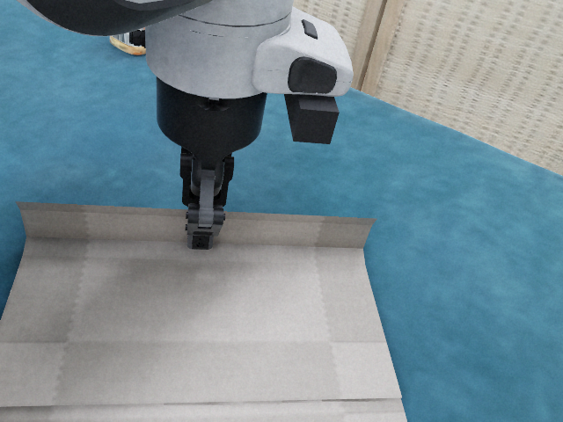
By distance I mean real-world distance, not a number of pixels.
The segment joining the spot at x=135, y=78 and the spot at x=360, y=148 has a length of 301 millimetres.
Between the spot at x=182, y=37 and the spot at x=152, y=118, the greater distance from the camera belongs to the spot at x=152, y=118.
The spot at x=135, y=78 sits 651 millimetres from the camera.
